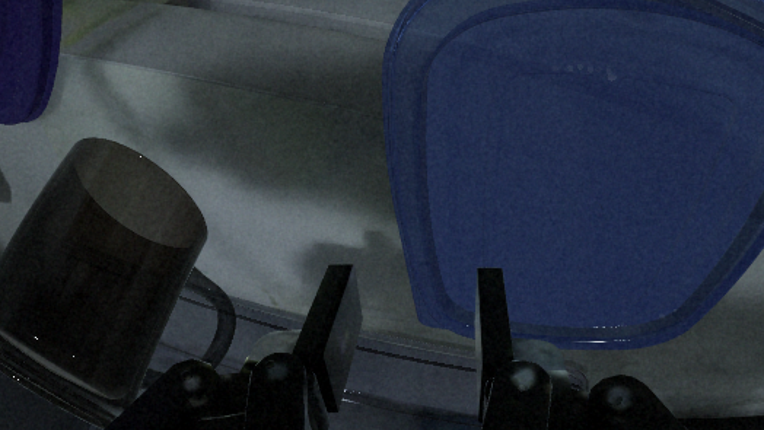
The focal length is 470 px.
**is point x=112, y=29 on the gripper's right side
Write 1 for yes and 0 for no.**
0

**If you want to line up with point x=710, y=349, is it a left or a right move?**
Right

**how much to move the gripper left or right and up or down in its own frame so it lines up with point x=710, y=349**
Right: 138 mm, down: 70 mm

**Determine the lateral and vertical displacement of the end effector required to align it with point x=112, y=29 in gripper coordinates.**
Left: 102 mm, up: 82 mm

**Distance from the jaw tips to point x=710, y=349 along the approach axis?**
Approx. 38 mm

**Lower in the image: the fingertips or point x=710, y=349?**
Point x=710, y=349

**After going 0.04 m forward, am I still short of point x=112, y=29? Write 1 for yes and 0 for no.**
0

